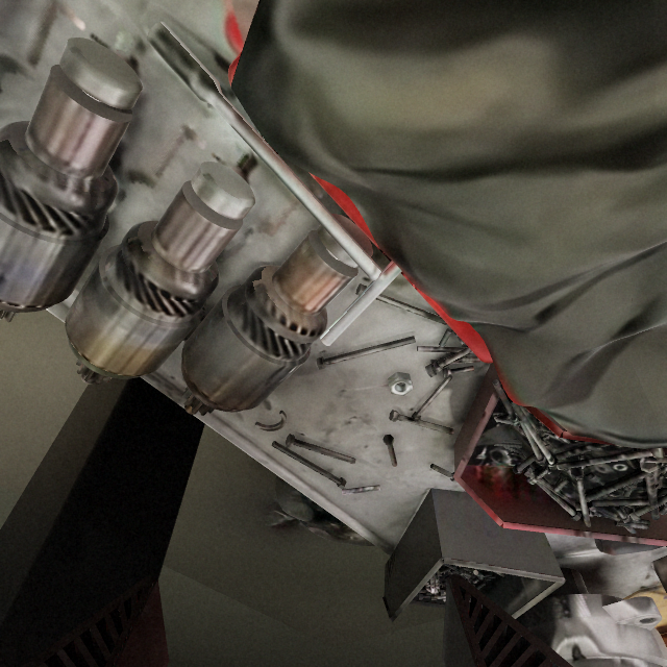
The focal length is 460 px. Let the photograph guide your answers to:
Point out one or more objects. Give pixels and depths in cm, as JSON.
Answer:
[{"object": "long grey metal bolt", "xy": [339, 483], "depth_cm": 39.2}, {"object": "starter armature", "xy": [270, 310], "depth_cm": 22.9}]

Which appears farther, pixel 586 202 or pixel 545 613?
pixel 545 613

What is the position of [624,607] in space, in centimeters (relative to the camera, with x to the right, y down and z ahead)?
(25.8, 24.2, 41.1)

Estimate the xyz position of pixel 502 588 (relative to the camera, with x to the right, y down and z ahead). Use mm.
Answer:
(157, 237, 431)

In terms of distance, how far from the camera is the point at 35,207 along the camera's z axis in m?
0.194

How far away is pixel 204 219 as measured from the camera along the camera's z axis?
0.205 meters

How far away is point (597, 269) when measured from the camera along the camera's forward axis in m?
0.099

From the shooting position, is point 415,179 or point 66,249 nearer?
point 415,179

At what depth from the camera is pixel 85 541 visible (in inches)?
20.43

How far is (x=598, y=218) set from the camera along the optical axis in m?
0.078

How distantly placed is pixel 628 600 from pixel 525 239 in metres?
0.471

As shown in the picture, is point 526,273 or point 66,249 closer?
point 526,273

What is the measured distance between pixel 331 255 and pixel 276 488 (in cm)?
167.5

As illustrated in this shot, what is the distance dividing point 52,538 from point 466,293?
22.05 inches

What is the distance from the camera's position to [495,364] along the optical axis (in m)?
0.166

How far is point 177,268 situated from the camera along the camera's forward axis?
221mm

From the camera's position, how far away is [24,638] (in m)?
0.433

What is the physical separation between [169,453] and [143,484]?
0.214 ft
